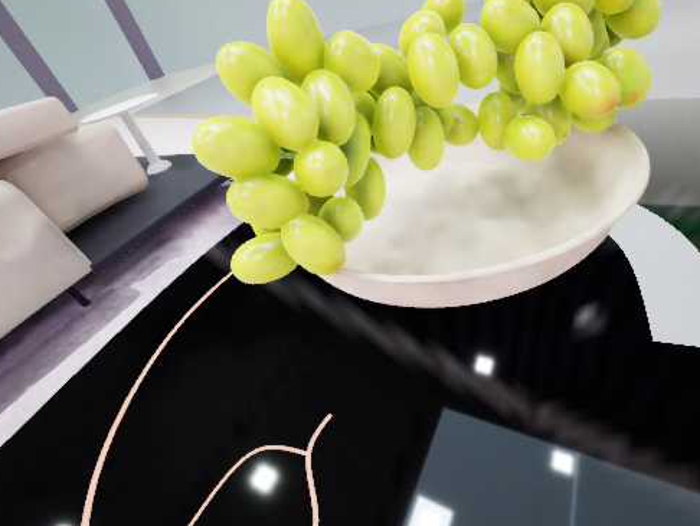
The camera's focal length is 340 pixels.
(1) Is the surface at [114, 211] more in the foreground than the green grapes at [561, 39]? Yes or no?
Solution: No
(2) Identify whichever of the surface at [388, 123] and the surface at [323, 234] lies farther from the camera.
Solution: It's the surface at [388, 123].
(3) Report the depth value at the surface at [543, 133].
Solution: Close to 16.5 centimetres.
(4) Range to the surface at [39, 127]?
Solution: Around 95.2 centimetres.
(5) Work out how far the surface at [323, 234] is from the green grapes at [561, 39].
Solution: Just about 14.5 centimetres.
